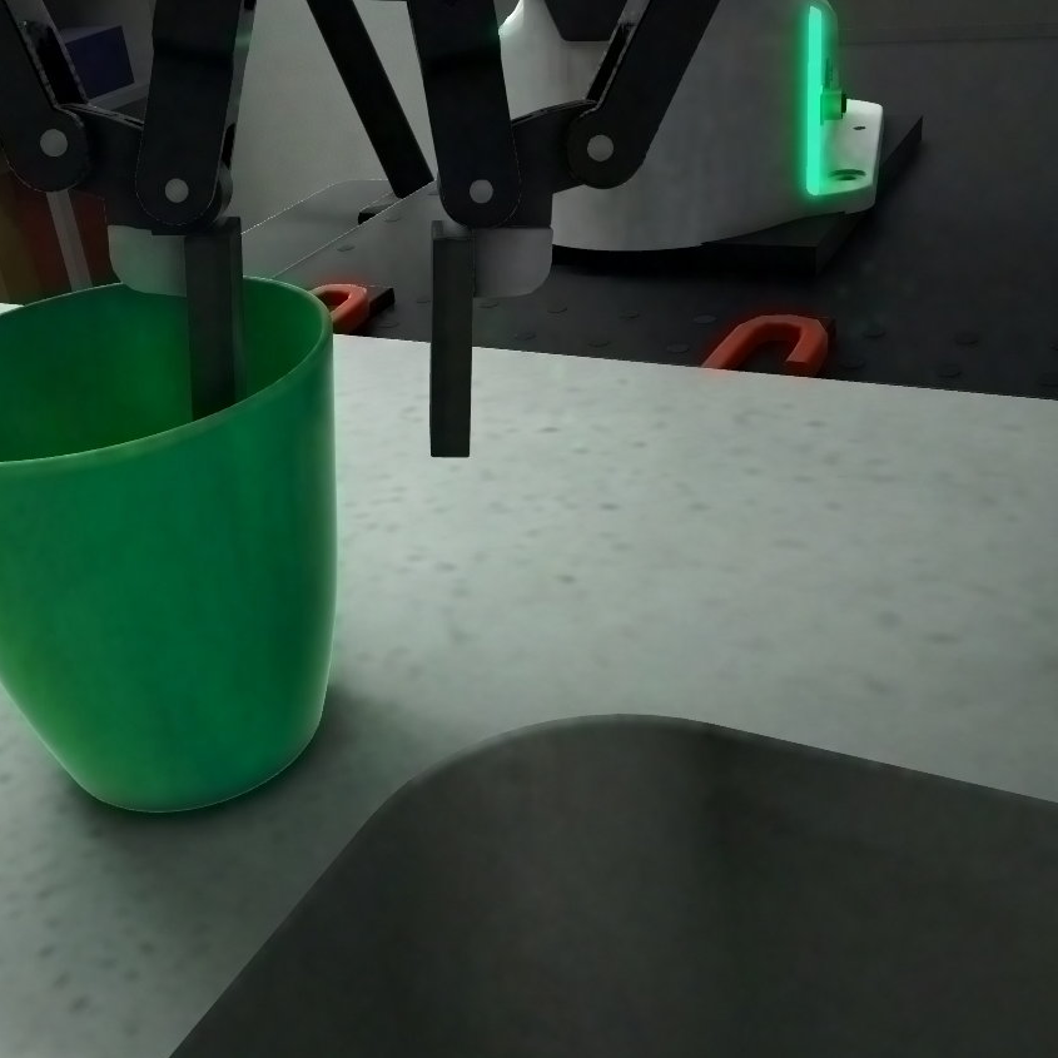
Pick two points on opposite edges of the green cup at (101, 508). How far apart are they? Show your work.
True span ≈ 9.8 cm
Opposite edges: (89, 288), (119, 807)
Apparent span = sqrt((119 - 89)^2 + (807 - 288)^2) = 520 px
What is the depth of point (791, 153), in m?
0.570
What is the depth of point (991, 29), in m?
1.052
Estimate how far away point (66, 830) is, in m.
0.245
